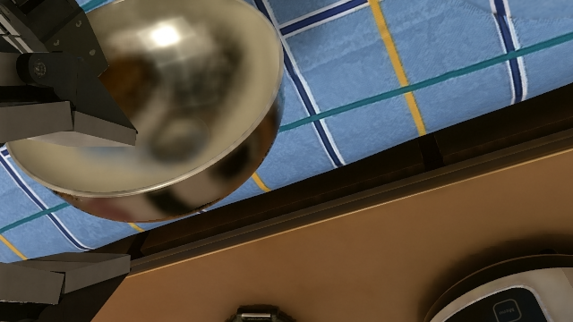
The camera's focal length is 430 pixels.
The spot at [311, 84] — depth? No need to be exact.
approximately 15 inches
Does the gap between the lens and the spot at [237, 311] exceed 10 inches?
yes
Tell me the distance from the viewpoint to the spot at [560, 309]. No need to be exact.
approximately 12 inches
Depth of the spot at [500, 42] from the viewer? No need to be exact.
approximately 13 inches
